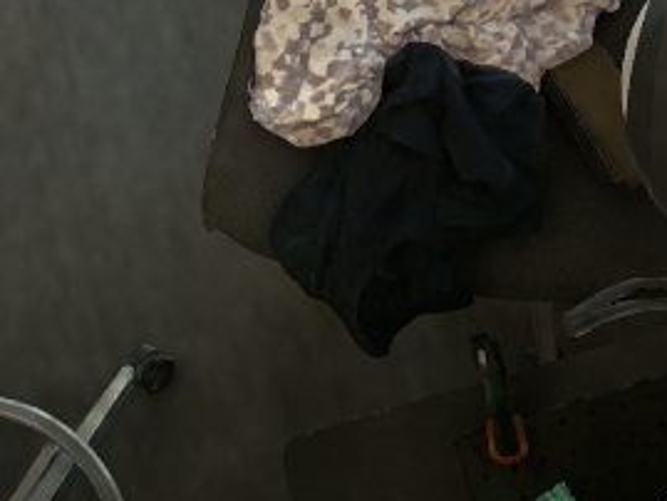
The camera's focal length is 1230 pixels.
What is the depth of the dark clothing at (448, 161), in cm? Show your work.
Physical size ≈ 28.1 cm
Edges: (320, 299), (525, 80)
Size in the image = √((525 − 320)² + (299 − 80)²) = 300 px
Distance from the camera = focal length × physical size / size in the image = 1230 × 28.1 / 300 = 115.2 cm
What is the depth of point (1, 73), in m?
2.139
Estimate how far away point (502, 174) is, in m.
1.087
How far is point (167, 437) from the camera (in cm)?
189.8
